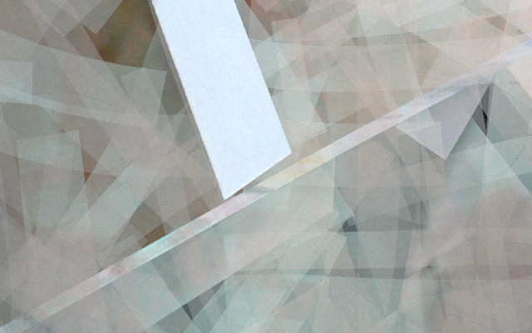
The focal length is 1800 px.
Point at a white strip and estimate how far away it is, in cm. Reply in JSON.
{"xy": [233, 130], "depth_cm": 72.0}
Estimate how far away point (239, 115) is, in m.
0.722
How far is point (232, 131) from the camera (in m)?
0.720
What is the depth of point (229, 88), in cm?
72.7
